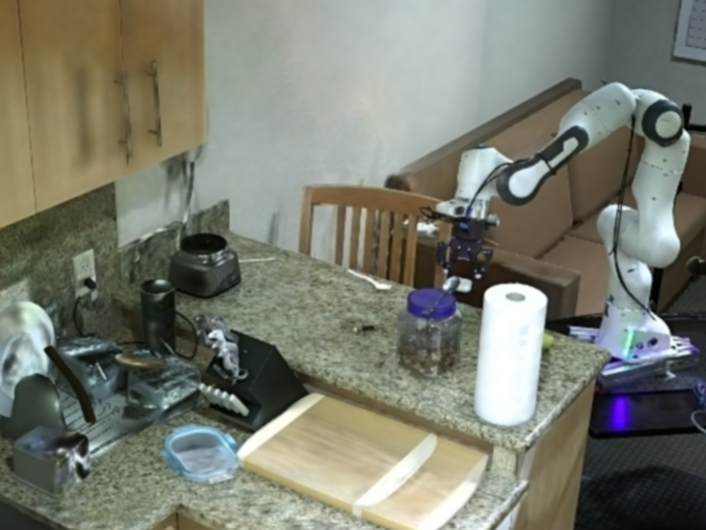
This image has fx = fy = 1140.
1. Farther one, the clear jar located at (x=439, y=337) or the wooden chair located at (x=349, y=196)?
My answer is the wooden chair.
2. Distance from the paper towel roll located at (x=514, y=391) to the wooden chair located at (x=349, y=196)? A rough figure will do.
About 4 feet.
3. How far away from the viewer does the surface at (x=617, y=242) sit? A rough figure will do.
It's about 10 feet away.
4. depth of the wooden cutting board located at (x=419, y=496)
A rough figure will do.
Estimated at 8 feet.
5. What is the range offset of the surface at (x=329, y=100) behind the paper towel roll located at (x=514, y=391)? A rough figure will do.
4 feet behind.
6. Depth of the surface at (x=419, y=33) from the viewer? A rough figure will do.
13 feet from the camera.
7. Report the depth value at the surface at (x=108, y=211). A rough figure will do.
It's 9 feet away.
